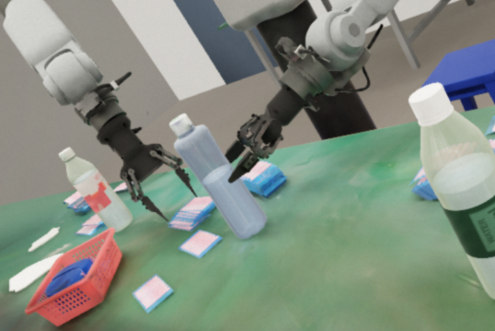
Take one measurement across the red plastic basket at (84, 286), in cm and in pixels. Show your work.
Actual size ≈ 21.7 cm
Edge pixels: (24, 310), (121, 256)
Size in the image = √((121 − 24)² + (310 − 256)²) = 111 px
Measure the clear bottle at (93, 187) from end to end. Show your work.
Actual size ≈ 20.7 cm
Edge pixels: (69, 157), (125, 227)
Size in the image = √((125 − 69)² + (227 − 157)²) = 90 px
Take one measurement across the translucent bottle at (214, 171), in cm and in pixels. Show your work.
Actual size ≈ 20.5 cm
Edge pixels: (186, 131), (257, 233)
Size in the image = √((257 − 186)² + (233 − 131)²) = 124 px
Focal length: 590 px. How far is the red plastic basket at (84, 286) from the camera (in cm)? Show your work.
Distance = focal length × actual size / size in the image = 590 × 21.7 / 111 = 115.3 cm
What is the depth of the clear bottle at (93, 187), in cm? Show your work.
Distance = focal length × actual size / size in the image = 590 × 20.7 / 90 = 135.7 cm
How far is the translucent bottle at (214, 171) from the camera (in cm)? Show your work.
Distance = focal length × actual size / size in the image = 590 × 20.5 / 124 = 97.5 cm
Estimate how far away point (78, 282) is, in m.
1.086
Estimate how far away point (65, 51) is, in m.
1.109
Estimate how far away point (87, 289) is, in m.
1.103
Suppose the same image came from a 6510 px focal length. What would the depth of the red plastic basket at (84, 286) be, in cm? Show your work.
Distance = focal length × actual size / size in the image = 6510 × 21.7 / 111 = 1272.7 cm
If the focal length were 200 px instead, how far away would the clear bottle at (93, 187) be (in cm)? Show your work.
Distance = focal length × actual size / size in the image = 200 × 20.7 / 90 = 46.0 cm
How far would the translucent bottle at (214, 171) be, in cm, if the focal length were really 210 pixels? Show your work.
Distance = focal length × actual size / size in the image = 210 × 20.5 / 124 = 34.7 cm
